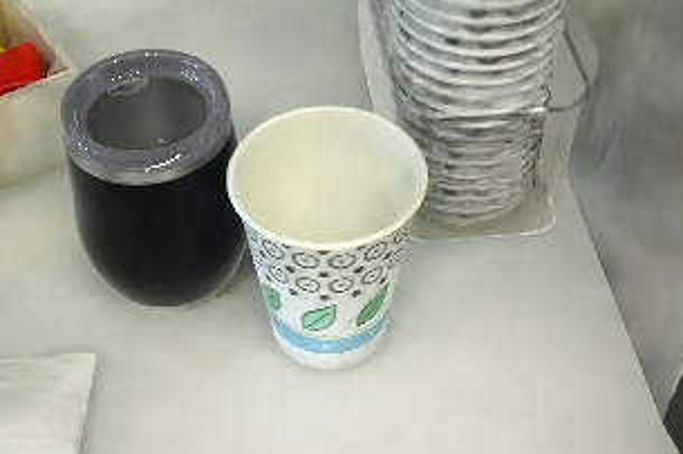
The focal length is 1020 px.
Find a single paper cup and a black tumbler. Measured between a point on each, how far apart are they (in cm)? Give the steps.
Single paper cup: pixel (321, 224), depth ≈ 53.1 cm
Black tumbler: pixel (160, 262), depth ≈ 48.9 cm
Difference across the image ≈ 7.6 cm
Depth difference = 53.1 − 48.9 = 4.2 cm
Straight-line distance = √(difference across the image² + depth difference²) = √(7.6² + 4.2²) = 8.7 cm
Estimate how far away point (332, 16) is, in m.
0.724
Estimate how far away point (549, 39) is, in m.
0.514
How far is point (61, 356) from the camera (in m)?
0.510
